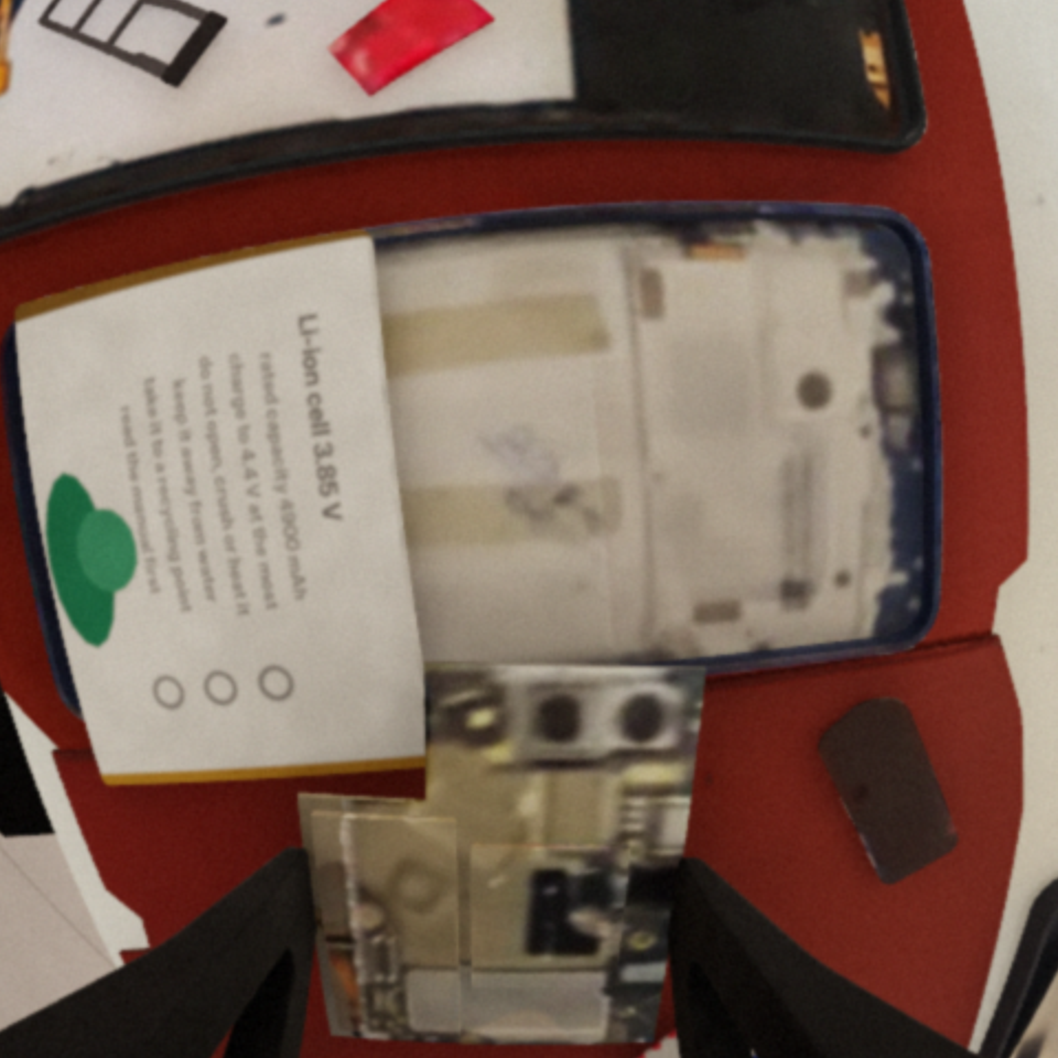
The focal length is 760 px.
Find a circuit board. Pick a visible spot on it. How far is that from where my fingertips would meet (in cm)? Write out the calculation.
Where the fingertips would meet: pixel (492, 888), depth: about 10.5 cm
Circuit board: pixel (505, 902), depth: about 10.3 cm
Forward = object depth - fingertip depth = 10.3 - 10.5 = -0.2 cm
Right of the fingertips: about 0.2 cm
Down from the fingertips: about 0.1 cm
Straight-line distance = sqrt(forward^2 + right^2 + down^2) = sqrt((-0.2)^2 + 0.2^2 + 0.1^2) = 0.3 cm
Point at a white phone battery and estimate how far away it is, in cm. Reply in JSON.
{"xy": [179, 598], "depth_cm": 11.3}
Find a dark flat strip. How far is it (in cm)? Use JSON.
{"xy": [904, 818], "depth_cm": 14.0}
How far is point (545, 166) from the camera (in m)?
0.110
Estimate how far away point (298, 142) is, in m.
0.105
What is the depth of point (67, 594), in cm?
11.2
